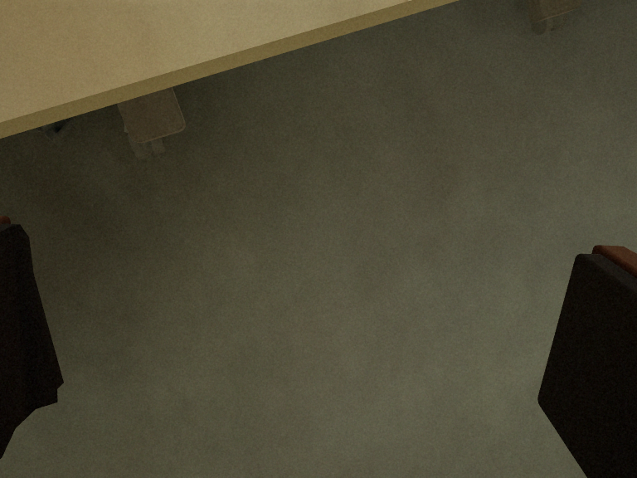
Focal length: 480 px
(1) If I drew a straight line from the spot at pixel (562, 315) to the spot at pixel (26, 341), how long would it be (millimetres)?
Solution: ~73 mm
(2) In this image, which is closer: the spot at pixel (368, 4) or the spot at pixel (26, 341)?
Solution: the spot at pixel (26, 341)
(3) Give me the depth of the spot at pixel (109, 33). [millimetres]
Solution: ~135 mm
(4) For the spot at pixel (562, 315) and the spot at pixel (83, 37), which is farther from the camera?
Solution: the spot at pixel (83, 37)
(5) The spot at pixel (49, 340) is how far from the camera (millimetres)?
Solution: ~67 mm
(6) Taking 40 mm as the threshold, is the spot at pixel (21, 249) beyond it from the camera? (yes/no)
Solution: yes
